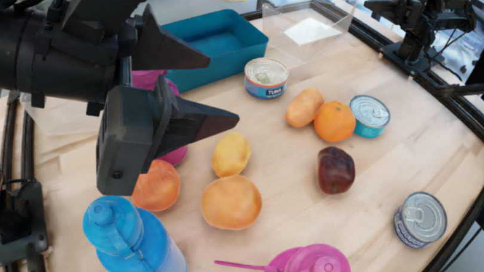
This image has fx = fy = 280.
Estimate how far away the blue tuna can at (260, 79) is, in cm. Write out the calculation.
True span ≈ 8.3 cm
Opposite edges: (244, 79), (287, 79)
Span in pixels = 287 − 244 = 43 px
Depth = focal length × true span ÷ span in pixels = 280 × 8.3 ÷ 43 = 54.0 cm
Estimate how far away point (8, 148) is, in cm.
39.7
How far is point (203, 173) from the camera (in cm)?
41.9
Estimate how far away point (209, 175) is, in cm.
41.7
